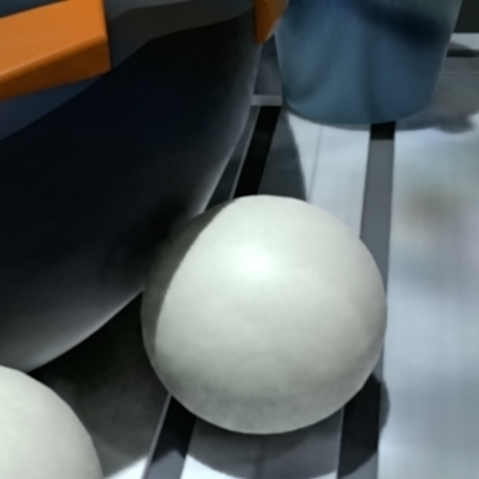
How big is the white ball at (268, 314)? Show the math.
Physical span ≈ 5.5 cm
Edges: (140, 314), (387, 314)
Span in pixels = 387 − 140 = 247 px
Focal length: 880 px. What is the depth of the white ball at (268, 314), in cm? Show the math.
Depth = focal length × physical span / span in pixels = 880 × 5.5 / 247 = 19.6 cm
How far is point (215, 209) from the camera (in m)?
0.20
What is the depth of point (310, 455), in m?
0.21
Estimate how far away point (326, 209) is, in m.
0.29
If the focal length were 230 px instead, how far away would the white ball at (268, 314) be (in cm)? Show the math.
Depth = focal length × physical span / span in pixels = 230 × 5.5 / 247 = 5.1 cm
